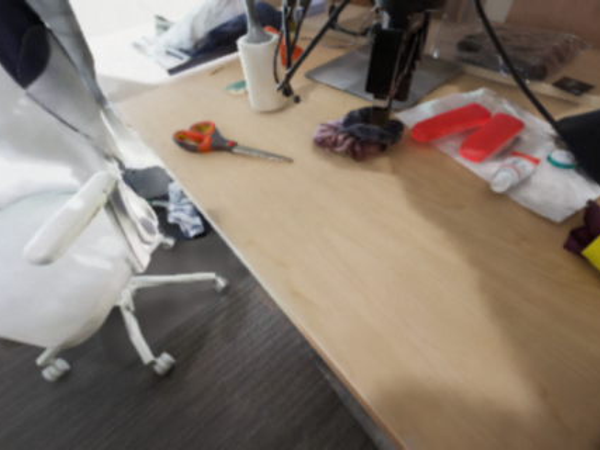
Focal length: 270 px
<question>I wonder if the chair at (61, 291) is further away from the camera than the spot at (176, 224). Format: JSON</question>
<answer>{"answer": false}</answer>
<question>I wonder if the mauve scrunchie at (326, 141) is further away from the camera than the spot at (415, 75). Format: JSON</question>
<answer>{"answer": false}</answer>
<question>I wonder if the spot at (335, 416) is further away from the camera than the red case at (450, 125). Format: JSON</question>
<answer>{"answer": true}</answer>
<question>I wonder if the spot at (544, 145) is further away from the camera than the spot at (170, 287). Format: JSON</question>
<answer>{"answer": false}</answer>
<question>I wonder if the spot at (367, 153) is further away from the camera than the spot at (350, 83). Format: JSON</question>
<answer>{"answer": false}</answer>
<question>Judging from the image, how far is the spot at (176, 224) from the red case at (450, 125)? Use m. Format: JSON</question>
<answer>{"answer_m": 1.308}</answer>
